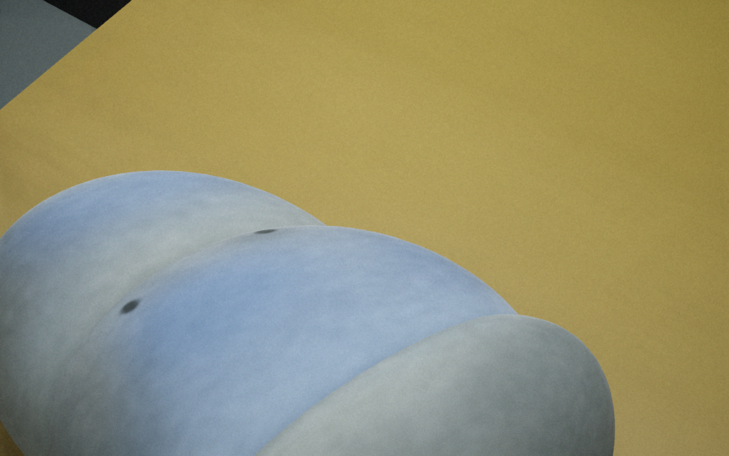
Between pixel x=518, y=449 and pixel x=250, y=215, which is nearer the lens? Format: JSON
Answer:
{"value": "pixel x=518, y=449"}
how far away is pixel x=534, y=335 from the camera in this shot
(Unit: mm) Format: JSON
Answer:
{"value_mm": 308}
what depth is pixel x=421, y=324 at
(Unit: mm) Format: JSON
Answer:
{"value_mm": 302}
